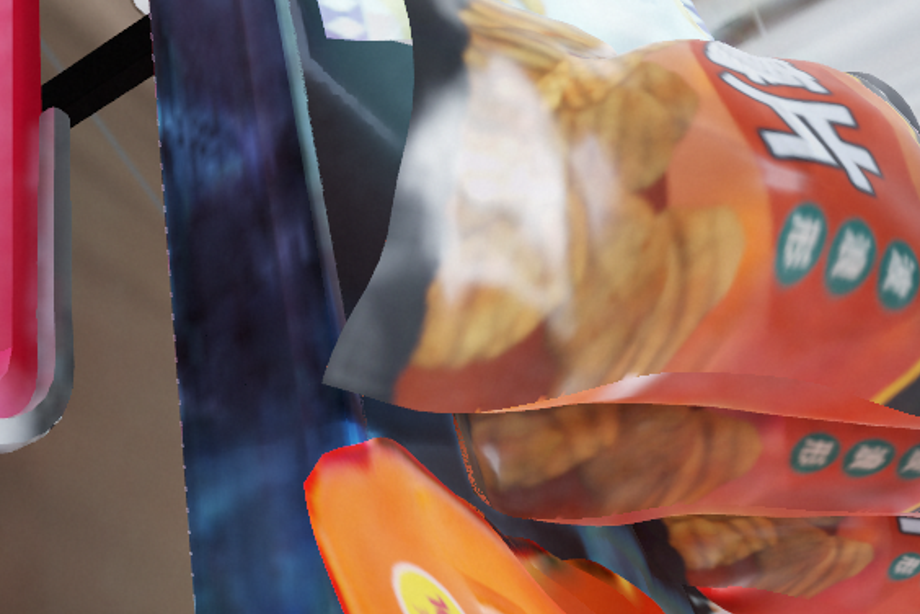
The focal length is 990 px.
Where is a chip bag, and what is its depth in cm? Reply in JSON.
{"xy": [560, 149], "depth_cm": 17.0}
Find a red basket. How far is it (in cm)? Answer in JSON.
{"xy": [0, 373], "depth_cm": 26.5}
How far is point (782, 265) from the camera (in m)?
0.179
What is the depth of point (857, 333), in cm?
19.2
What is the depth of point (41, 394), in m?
0.261
